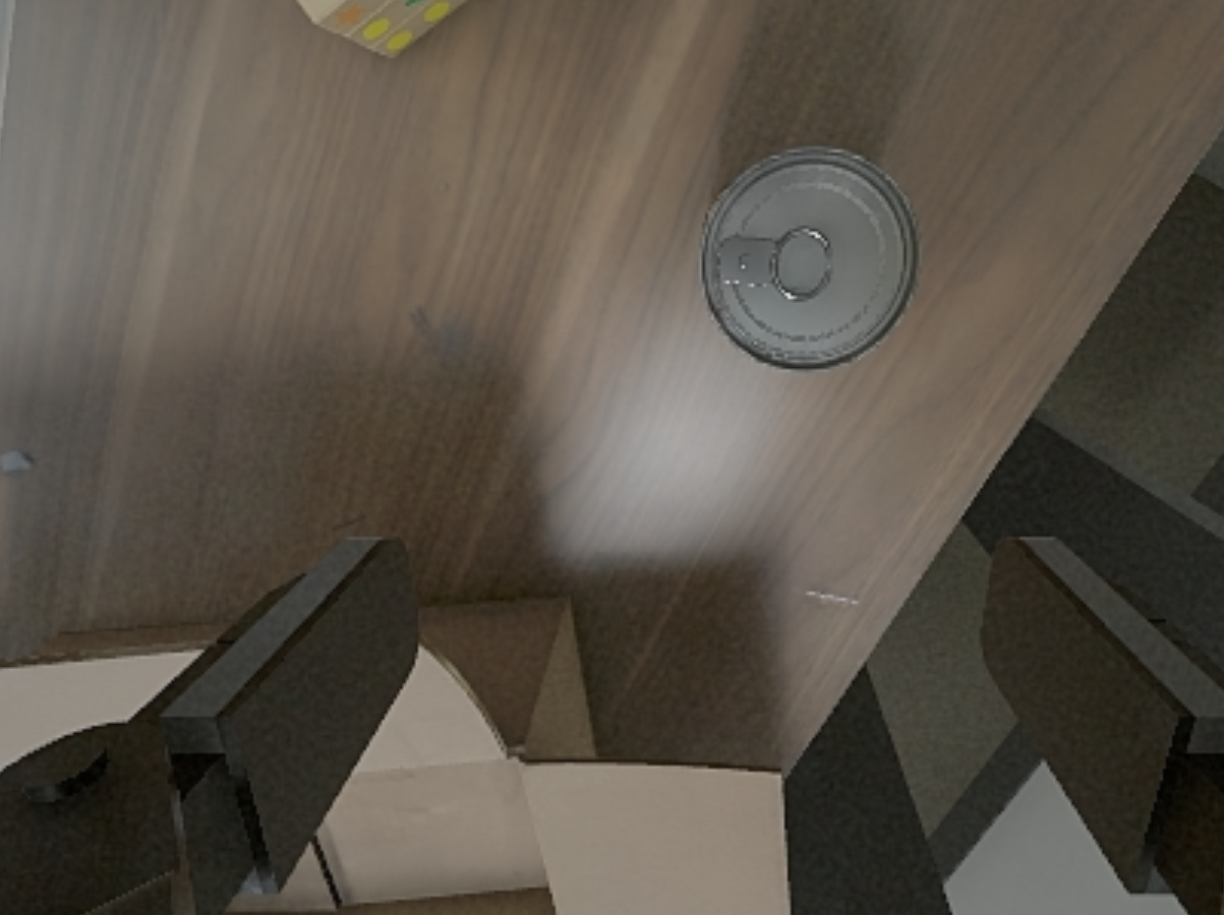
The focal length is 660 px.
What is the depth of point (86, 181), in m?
0.290
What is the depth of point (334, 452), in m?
0.328
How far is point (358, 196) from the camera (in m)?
0.291
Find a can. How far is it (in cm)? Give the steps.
Position in the image: (810, 269)
Opposite edges: (810, 146), (810, 371)
Apparent size = 371 - 146 = 225 px
True size: about 6.6 cm
Distance = focal length * true size / apparent size = 660 * 6.6 / 225 = 19.4 cm
